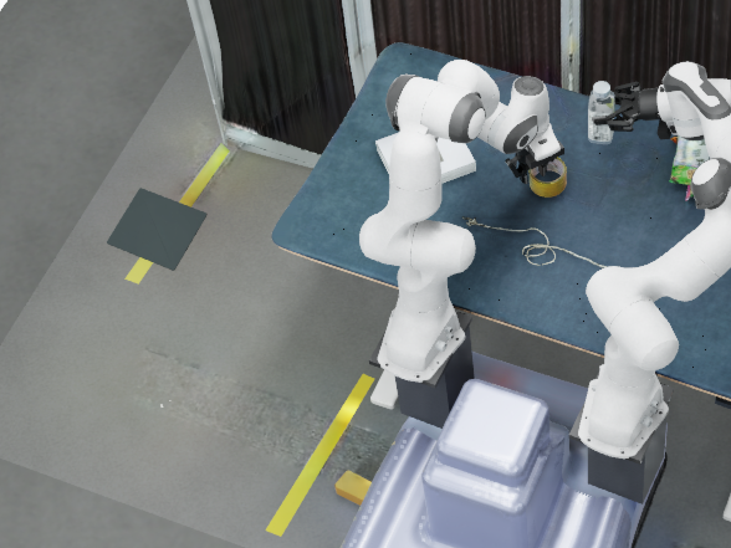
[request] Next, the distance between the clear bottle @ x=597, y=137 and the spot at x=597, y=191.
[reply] Somewhere around 14 cm.
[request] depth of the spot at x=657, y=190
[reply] That's 441 cm.
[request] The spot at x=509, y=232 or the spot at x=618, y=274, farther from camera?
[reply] the spot at x=509, y=232
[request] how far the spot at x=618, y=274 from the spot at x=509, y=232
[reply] Somewhere around 61 cm.
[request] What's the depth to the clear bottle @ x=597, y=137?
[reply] That's 437 cm.
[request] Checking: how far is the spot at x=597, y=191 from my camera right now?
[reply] That's 443 cm.
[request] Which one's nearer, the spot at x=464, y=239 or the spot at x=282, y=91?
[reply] The closer one is the spot at x=464, y=239.
